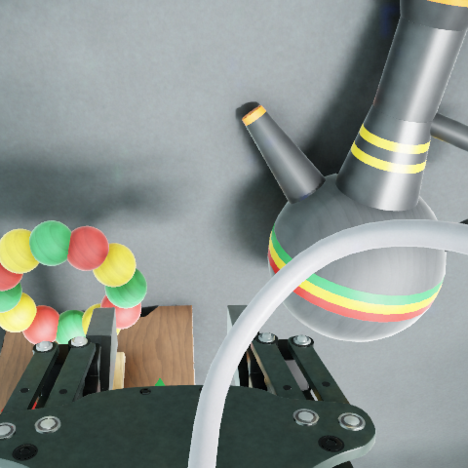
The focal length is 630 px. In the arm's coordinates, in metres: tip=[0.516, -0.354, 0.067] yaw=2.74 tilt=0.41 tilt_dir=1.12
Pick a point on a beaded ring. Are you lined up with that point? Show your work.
Beaded ring: at (116, 266)
Going straight down, the gripper lands at: (172, 181)
Gap right in the picture ~ -0.020 m
Gap up in the picture ~ 0.010 m, after correcting for the viewing angle (in raw pixels, the point is below the landing spot)
Picture right, in the arm's axes = (cos(yaw), sin(yaw)) = (cos(2.74), sin(2.74)) = (-0.920, 0.391)
Picture up, in the arm's axes = (-sin(yaw), cos(yaw)) = (-0.391, -0.920)
Move = gap right * picture right + gap up * picture up = -0.020 * (-0.920, 0.391) + 0.010 * (-0.391, -0.920) = (0.014, -0.017) m
Target = tip + move = (0.516, -0.354) + (0.014, -0.017) = (0.530, -0.371) m
Distance to move = sqrt(0.014**2 + (-0.017)**2) = 0.022 m
Lined up (within 0.02 m)? 0.022 >= 0.02, so no
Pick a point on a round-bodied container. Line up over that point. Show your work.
Round-bodied container: at (424, 27)
Going straight down, the gripper lands at: (172, 181)
Gap right in the picture ~ 0.078 m
Gap up in the picture ~ 0.082 m
Picture right, in the arm's axes = (cos(yaw), sin(yaw)) = (cos(2.74), sin(2.74)) = (-0.920, 0.391)
Picture up, in the arm's axes = (-sin(yaw), cos(yaw)) = (-0.391, -0.920)
Move = gap right * picture right + gap up * picture up = 0.078 * (-0.920, 0.391) + 0.082 * (-0.391, -0.920) = (-0.104, -0.045) m
Target = tip + move = (0.516, -0.354) + (-0.104, -0.045) = (0.412, -0.399) m
Distance to move = sqrt((-0.104)**2 + (-0.045)**2) = 0.113 m
Lined up before the move (within 0.02 m)? 0.113 >= 0.02, so no
